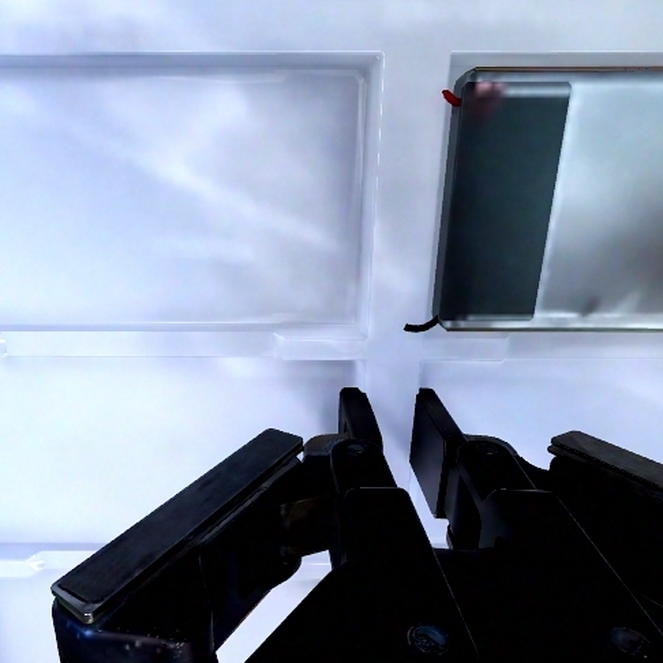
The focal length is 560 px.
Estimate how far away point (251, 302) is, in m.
0.159
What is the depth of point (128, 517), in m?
0.185
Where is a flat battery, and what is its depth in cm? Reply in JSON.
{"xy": [624, 176], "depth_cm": 13.7}
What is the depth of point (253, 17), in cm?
12.8
